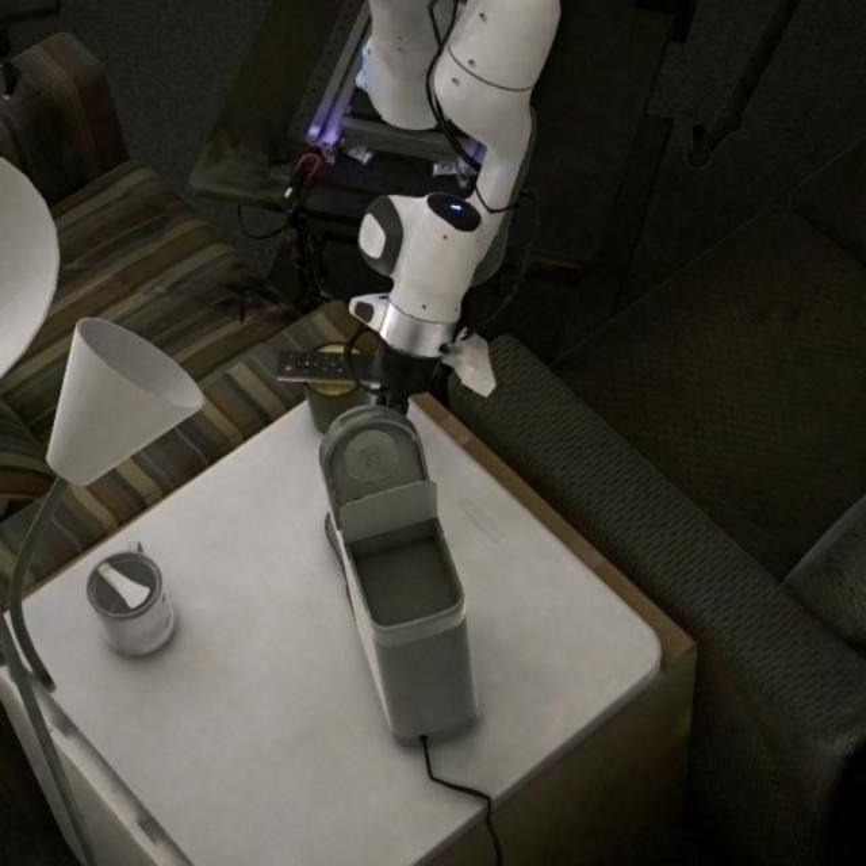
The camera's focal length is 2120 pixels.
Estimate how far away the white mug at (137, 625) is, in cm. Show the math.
True size: about 8.6 cm
Endpoints: (107, 637), (173, 612)
Size in pixels = sqrt((173 - 107)^2 + (637 - 612)^2) = 71 px
Distance from the camera = focal length * true size / size in pixels = 2120 * 8.6 / 71 = 256.8 cm
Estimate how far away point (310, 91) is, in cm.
304.2
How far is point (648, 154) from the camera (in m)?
3.76
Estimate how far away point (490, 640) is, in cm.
259.2
